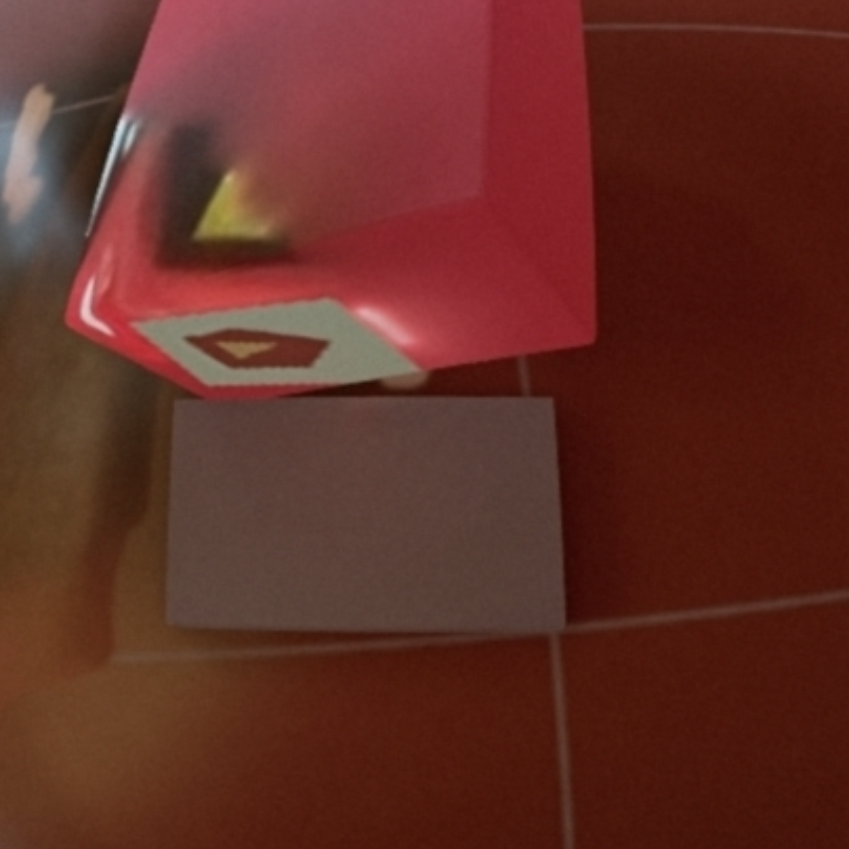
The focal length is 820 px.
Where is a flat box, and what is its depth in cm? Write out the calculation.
Position in the image: (400, 524)
Edge pixels: (168, 514), (561, 514)
Apparent span = 561 - 168 = 393 px
True span ≈ 14.9 cm
Distance = focal length * true span / apparent span = 820 * 14.9 / 393 = 31.1 cm
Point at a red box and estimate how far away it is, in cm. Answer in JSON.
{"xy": [347, 133], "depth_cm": 21.1}
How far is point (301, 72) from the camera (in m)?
0.232
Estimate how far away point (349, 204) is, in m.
0.202
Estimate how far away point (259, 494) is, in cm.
30.9
